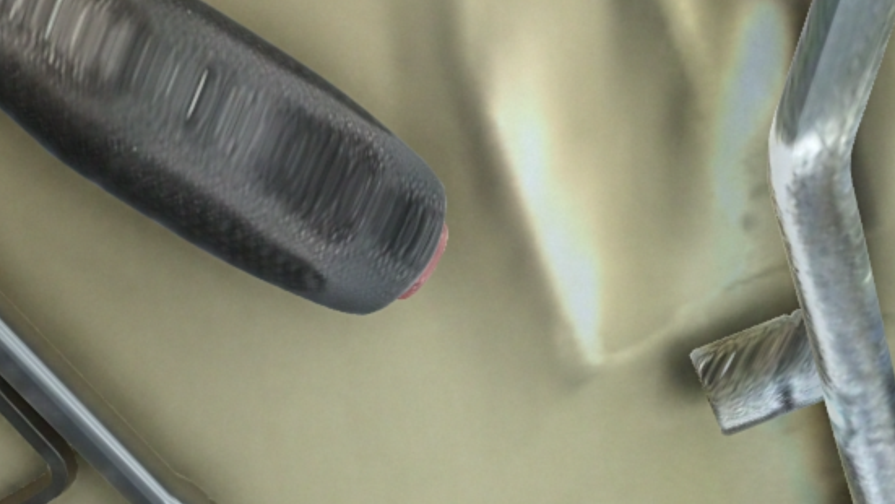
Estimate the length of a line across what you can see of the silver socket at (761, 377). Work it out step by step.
True size: about 1.6 cm
Edges: (744, 330), (777, 417)
Size in pixels = sqrt((777 - 744)^2 + (417 - 330)^2) = 93 px
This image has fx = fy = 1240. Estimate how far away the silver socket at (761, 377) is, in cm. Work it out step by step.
Depth = focal length * true size / size in pixels = 1240 * 1.6 / 93 = 21.3 cm
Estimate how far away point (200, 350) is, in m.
0.22
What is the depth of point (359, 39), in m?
0.20
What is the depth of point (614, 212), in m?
0.21
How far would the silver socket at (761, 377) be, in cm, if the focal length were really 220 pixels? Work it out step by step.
Depth = focal length * true size / size in pixels = 220 * 1.6 / 93 = 3.8 cm
